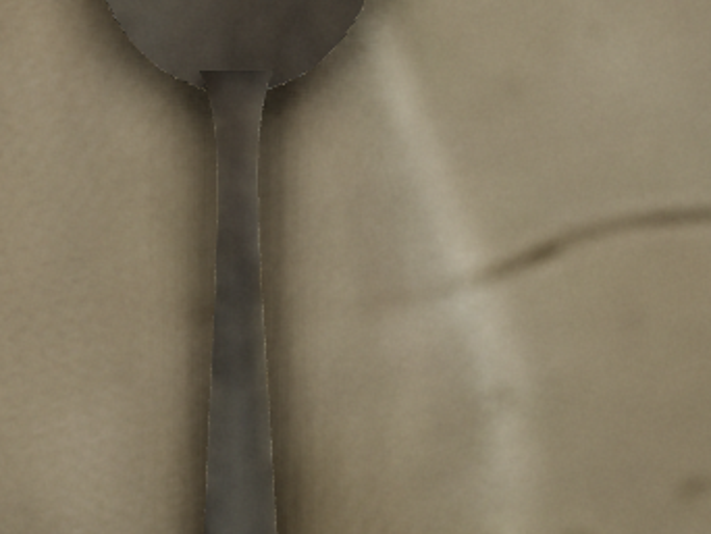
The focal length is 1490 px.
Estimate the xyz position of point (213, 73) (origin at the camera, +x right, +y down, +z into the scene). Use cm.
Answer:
(-1.9, -2.6, 19.7)

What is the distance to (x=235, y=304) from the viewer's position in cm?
18.7

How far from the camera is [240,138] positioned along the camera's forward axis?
193mm

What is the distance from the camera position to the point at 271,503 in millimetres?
189

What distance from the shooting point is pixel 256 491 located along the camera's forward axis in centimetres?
18.8

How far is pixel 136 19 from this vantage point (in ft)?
0.65

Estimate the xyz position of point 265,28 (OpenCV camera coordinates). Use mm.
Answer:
(-12, -32, 201)

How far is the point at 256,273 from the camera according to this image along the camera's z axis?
0.19 m

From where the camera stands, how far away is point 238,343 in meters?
0.19

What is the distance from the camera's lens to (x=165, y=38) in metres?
0.20

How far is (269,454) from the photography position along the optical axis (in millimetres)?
188

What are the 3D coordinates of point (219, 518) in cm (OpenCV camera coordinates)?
(-1.7, 3.2, 18.8)
